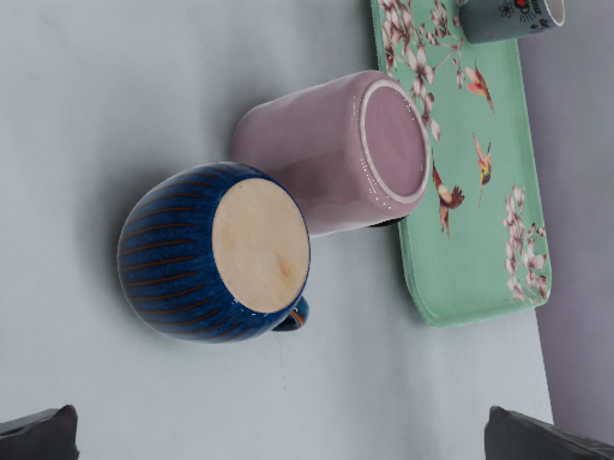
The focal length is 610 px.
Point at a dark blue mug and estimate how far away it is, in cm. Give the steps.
Location: (229, 230)
Endpoints: (117, 253), (310, 253)
Span in pixels = 310 - 117 = 193 px
Real span ≈ 9.1 cm
Depth = focal length · real span / span in pixels = 610 · 9.1 / 193 = 28.8 cm
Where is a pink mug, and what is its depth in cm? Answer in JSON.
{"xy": [345, 150], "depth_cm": 30.8}
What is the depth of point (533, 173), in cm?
70.1
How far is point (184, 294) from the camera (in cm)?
25.7
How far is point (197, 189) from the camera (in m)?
0.264
